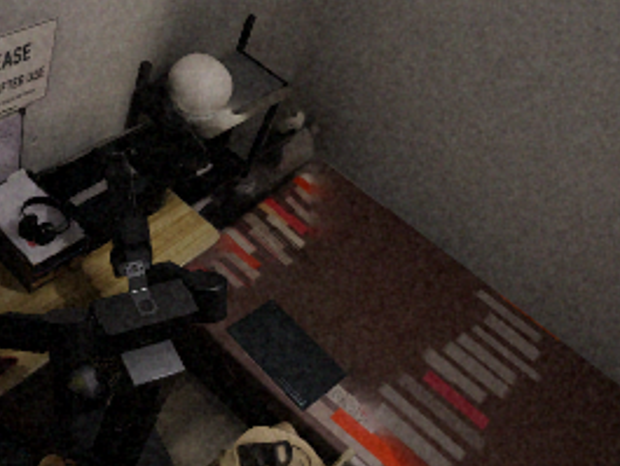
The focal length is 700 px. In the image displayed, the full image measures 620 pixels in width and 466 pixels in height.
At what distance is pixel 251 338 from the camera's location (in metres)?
2.89

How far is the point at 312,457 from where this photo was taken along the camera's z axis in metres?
2.60

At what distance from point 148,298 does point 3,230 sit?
75.1 centimetres

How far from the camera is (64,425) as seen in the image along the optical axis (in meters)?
2.47

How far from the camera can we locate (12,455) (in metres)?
1.88

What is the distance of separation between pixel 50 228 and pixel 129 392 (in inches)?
26.85

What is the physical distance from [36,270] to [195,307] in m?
0.72

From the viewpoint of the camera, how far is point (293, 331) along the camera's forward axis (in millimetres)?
3003

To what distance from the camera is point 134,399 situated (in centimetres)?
178.2

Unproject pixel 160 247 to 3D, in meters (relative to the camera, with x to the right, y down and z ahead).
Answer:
(-0.560, 0.053, 2.577)

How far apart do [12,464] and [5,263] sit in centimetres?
70.0

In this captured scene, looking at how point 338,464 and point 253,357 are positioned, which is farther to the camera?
point 253,357

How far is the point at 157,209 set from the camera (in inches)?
105.12

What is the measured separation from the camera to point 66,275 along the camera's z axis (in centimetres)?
232.8

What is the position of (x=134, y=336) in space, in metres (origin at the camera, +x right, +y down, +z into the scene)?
(-0.436, 0.259, 1.696)
